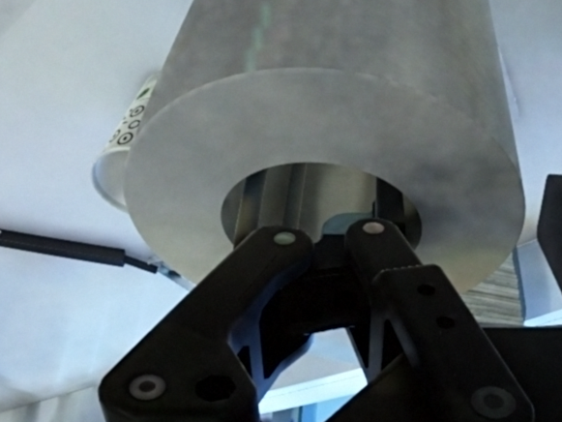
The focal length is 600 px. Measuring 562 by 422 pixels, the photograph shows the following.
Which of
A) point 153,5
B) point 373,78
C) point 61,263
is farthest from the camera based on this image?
point 61,263

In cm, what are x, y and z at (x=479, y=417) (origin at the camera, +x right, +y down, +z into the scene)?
(2.4, 2.6, 6.9)

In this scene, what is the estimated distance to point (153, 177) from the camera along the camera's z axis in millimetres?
146

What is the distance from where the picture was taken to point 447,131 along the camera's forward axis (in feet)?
0.398

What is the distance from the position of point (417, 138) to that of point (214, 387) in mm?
69

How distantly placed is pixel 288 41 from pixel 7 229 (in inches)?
30.03

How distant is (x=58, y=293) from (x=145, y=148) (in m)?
0.845

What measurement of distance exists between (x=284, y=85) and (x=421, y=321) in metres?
0.055

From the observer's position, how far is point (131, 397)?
0.080 m

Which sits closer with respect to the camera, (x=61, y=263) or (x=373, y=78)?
(x=373, y=78)

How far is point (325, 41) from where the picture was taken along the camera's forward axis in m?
0.119

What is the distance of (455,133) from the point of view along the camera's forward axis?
121 mm

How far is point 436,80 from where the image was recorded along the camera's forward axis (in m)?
0.119

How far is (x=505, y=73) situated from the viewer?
0.483 m

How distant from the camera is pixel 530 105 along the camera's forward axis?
510 mm

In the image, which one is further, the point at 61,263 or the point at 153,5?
the point at 61,263

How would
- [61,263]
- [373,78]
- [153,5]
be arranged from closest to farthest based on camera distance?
[373,78]
[153,5]
[61,263]

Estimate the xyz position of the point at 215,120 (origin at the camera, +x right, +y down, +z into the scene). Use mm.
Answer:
(-14, -19, 128)

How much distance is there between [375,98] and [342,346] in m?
0.419

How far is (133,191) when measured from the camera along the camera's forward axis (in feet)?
0.495

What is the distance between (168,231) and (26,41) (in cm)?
44.5

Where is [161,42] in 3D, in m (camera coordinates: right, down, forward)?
(-0.108, -0.147, 0.507)
